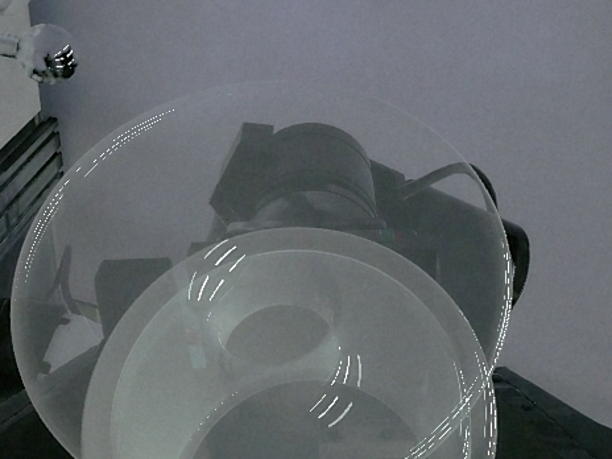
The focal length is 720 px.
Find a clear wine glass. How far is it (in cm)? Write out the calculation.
Pixel: (235, 271)
Endpoints: (12, 296), (511, 296)
Size in pixels = 511 - 12 = 499 px
Physical size ≈ 5.4 cm
Distance = focal length × physical size / size in pixels = 720 × 5.4 / 499 = 7.8 cm
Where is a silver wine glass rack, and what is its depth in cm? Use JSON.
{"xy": [44, 61], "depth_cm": 17.3}
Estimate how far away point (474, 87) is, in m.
0.75
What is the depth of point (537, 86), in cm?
73.7
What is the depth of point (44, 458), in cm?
10.7
